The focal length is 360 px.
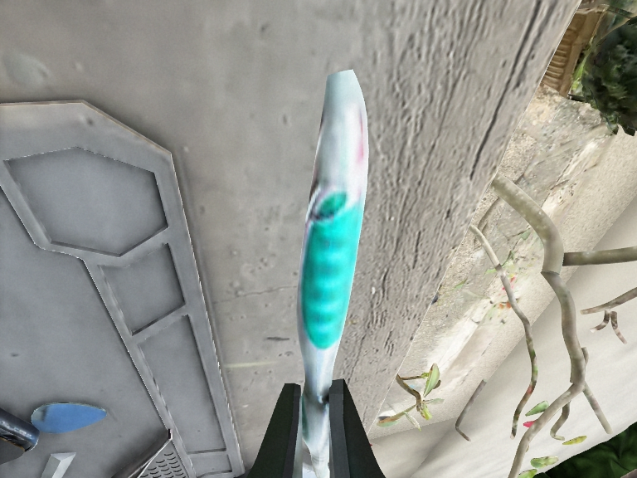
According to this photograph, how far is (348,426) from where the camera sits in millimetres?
84

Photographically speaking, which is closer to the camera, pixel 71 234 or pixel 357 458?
pixel 357 458

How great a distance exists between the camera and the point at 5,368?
16.4 centimetres

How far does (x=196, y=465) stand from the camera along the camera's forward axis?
0.282 metres

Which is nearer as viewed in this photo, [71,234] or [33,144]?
[33,144]

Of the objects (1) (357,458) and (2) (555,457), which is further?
(2) (555,457)

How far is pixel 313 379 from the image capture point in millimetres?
91

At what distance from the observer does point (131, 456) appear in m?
0.244

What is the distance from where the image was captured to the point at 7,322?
0.490ft

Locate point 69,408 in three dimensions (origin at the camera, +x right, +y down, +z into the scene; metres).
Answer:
(-0.134, 0.091, 0.191)

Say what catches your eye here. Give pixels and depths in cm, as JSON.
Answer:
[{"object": "light grey strip", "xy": [58, 468], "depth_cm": 22.0}, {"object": "blue plastic pick", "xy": [46, 414], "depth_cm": 18.9}]

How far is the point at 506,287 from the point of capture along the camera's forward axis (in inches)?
25.12

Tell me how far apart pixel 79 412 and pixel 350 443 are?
187mm

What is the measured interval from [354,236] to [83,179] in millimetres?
108

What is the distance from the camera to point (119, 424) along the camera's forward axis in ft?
0.714

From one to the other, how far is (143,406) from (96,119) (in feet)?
0.575

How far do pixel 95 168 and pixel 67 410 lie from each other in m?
0.148

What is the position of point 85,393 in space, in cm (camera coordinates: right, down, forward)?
(-12.5, 8.3, 19.1)
